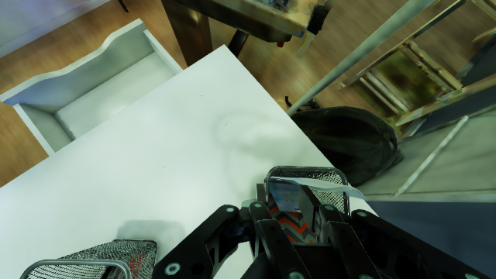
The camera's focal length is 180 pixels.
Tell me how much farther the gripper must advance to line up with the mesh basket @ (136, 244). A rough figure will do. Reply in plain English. Close to 6 centimeters.
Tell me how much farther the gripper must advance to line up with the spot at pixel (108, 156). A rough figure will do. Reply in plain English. Close to 13 centimeters.
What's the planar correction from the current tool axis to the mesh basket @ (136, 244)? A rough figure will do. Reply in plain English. The gripper should go 19 centimeters to the left and 11 centimeters down.
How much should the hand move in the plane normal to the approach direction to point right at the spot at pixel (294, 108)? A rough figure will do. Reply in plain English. The in-plane displacement from the gripper axis to the spot at pixel (294, 108) amounts to 11 centimeters to the right and 9 centimeters up.
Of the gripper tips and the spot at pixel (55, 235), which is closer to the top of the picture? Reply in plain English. The gripper tips are closer to the top edge than the spot at pixel (55, 235).
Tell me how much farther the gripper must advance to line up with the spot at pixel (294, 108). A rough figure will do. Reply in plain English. Close to 41 centimeters.
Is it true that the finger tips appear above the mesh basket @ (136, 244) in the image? Yes.
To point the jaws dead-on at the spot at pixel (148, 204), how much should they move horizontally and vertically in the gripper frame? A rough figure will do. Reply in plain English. Aligning the claw with the spot at pixel (148, 204) in the gripper frame takes 19 centimeters to the left and 7 centimeters down.
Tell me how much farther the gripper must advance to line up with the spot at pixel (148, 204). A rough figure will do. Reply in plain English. Close to 11 centimeters.
